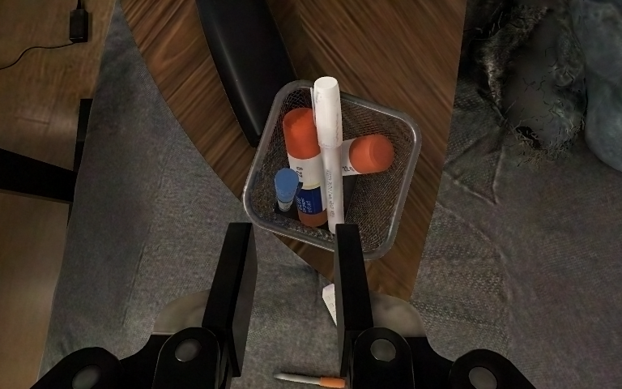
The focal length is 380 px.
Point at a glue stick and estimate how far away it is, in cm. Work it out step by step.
Position in the image: (370, 158)
Edges: (364, 136), (369, 173)
Span in the image = √((369 - 364)² + (173 - 136)²) = 37 px
Physical span ≈ 2.6 cm
Depth = focal length × physical span / span in the image = 380 × 2.6 / 37 = 26.7 cm
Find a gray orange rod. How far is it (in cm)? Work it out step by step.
Position in the image: (320, 381)
Edges: (273, 377), (344, 383)
Span in the image = √((344 - 273)² + (383 - 377)²) = 71 px
Physical span ≈ 14.2 cm
Depth = focal length × physical span / span in the image = 380 × 14.2 / 71 = 76.0 cm
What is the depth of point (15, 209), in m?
1.237
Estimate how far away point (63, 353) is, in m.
0.792
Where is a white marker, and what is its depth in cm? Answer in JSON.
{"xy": [328, 86], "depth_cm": 22.6}
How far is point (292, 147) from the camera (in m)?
0.260
